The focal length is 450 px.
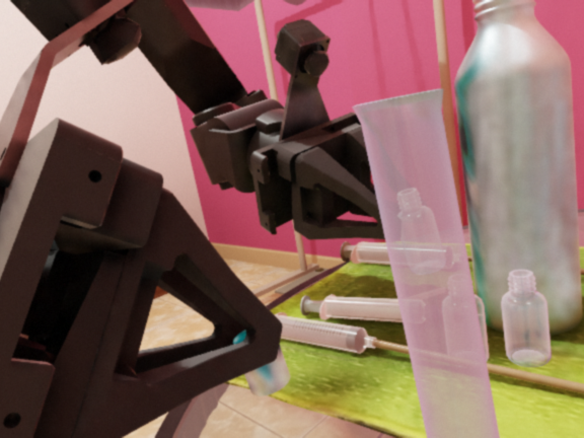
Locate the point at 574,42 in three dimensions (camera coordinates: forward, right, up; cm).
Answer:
(144.3, 93.1, 58.3)

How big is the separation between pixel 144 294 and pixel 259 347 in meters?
0.052

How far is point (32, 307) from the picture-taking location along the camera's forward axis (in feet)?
0.452

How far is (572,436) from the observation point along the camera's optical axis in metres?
0.192

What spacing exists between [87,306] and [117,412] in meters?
0.027

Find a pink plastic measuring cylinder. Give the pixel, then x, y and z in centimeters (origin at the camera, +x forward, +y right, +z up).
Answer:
(422, 279), at (11.7, 3.4, -1.6)

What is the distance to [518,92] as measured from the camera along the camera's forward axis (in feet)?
0.784

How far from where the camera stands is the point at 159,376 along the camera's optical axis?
127mm

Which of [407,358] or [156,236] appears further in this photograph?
[407,358]

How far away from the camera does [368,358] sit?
0.285 m

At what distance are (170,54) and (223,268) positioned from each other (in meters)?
0.518

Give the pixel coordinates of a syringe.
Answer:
(349, 310)

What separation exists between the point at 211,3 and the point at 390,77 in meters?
0.855

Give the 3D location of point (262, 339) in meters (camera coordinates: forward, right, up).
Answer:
(0.161, -0.011, -0.043)

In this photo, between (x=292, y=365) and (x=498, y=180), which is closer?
(x=498, y=180)

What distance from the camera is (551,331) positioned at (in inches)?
10.55

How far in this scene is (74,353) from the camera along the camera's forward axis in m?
0.102

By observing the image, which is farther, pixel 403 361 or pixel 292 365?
pixel 292 365

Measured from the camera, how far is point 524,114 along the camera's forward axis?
9.48 inches
